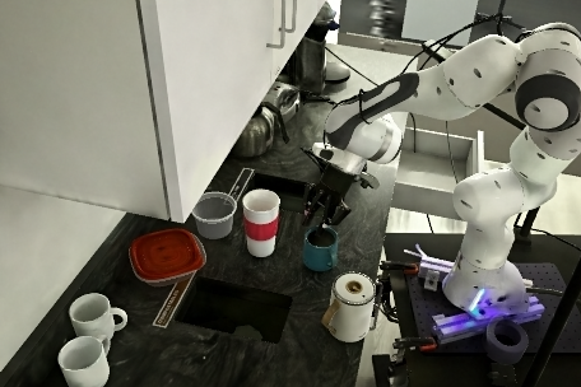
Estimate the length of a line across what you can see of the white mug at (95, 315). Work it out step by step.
Physical size ≈ 11.3 cm
Edges: (69, 313), (127, 318)
Apparent size = √((127 - 69)² + (318 - 313)²) = 58 px
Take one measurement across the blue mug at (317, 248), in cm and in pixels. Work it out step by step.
Physical size ≈ 8.4 cm
Edges: (303, 248), (337, 248)
Apparent size = 337 - 303 = 34 px
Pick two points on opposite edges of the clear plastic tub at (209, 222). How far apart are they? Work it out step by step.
Physical size ≈ 12.8 cm
Edges: (207, 237), (217, 192)
Apparent size = √((217 - 207)² + (237 - 192)²) = 46 px
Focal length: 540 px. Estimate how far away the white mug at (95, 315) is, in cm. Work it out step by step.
Depth = focal length · physical size / apparent size = 540 · 11.3 / 58 = 105.2 cm
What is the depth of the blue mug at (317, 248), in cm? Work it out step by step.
Depth = focal length · physical size / apparent size = 540 · 8.4 / 34 = 133.4 cm
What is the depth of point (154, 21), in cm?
59.7
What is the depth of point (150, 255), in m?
1.285
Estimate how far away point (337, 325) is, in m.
1.171
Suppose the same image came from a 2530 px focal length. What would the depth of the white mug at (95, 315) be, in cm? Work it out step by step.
Depth = focal length · physical size / apparent size = 2530 · 11.3 / 58 = 492.9 cm
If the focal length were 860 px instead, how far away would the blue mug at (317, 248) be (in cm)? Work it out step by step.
Depth = focal length · physical size / apparent size = 860 · 8.4 / 34 = 212.5 cm
